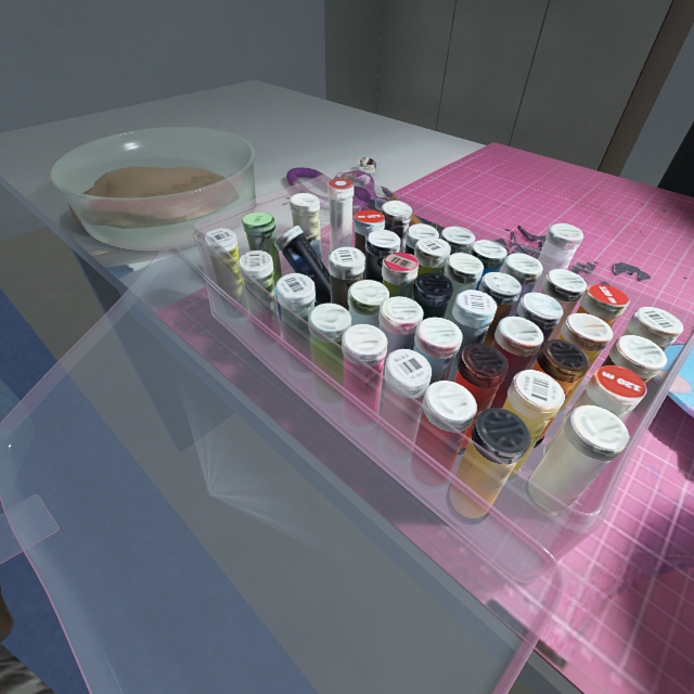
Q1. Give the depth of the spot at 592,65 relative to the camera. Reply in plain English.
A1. The camera's distance to the spot at 592,65 comes out to 5.0 feet.

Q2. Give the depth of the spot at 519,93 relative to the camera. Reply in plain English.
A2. The camera's distance to the spot at 519,93 comes out to 5.7 feet.

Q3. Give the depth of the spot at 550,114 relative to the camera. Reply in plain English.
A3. The camera's distance to the spot at 550,114 comes out to 5.6 feet.

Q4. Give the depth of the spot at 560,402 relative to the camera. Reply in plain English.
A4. The camera's distance to the spot at 560,402 comes out to 0.5 feet.

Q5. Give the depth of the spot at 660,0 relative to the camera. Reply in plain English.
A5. The camera's distance to the spot at 660,0 comes out to 4.4 feet.

